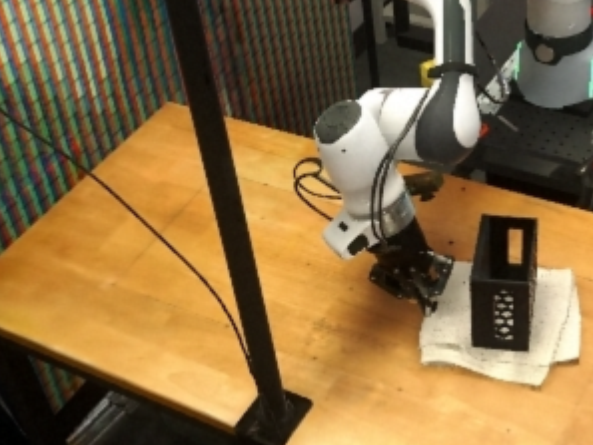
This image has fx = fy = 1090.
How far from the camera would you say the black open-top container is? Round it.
The camera is 5 ft from the black open-top container.
